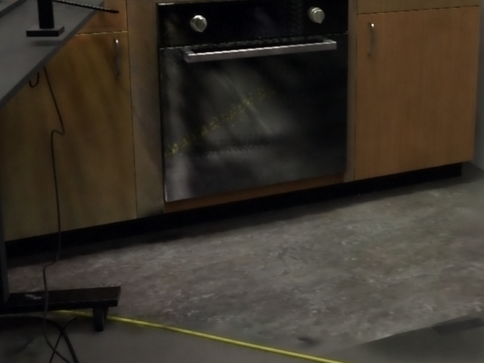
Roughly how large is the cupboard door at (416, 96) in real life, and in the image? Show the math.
True span ~ 56.6 cm
Endpoints: (416, 169), (418, 9)
Span in the image = sqrt((418 - 416)**2 + (169 - 9)**2) = 160 px
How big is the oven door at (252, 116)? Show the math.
True span ~ 59.7 cm
Endpoints: (161, 124), (347, 109)
Span in the image = sqrt((347 - 161)**2 + (124 - 109)**2) = 187 px
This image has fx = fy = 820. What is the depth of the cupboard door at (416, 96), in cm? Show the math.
Distance from the camera = focal length * true span / span in the image = 820 * 56.6 / 160 = 290.1 cm
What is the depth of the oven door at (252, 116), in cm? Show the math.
Distance from the camera = focal length * true span / span in the image = 820 * 59.7 / 187 = 261.8 cm
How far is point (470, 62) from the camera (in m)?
2.87
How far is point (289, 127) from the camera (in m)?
2.57
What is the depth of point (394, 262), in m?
2.38
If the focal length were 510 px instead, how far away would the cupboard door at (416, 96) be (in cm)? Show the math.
Distance from the camera = focal length * true span / span in the image = 510 * 56.6 / 160 = 180.4 cm
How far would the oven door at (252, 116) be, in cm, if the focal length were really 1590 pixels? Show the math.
Distance from the camera = focal length * true span / span in the image = 1590 * 59.7 / 187 = 507.6 cm
